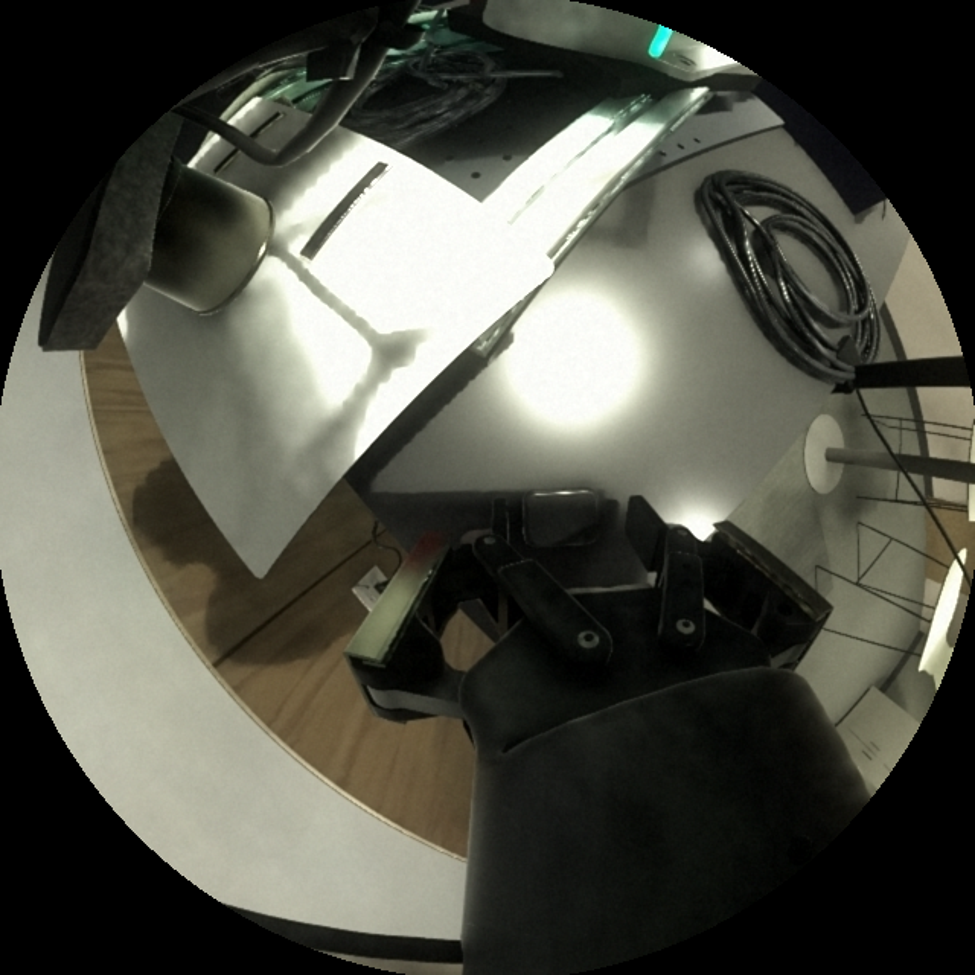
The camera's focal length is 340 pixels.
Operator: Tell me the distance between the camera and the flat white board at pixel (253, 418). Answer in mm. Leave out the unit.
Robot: 129
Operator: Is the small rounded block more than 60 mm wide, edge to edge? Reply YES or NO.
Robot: NO
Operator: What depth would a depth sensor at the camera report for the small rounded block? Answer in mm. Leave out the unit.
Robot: 179
